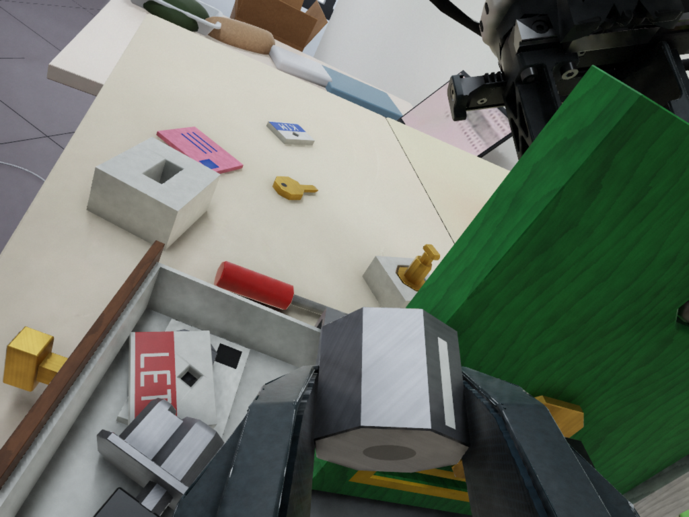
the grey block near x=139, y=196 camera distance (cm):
29.4
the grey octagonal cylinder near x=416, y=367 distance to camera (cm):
8.5
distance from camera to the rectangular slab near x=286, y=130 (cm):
54.0
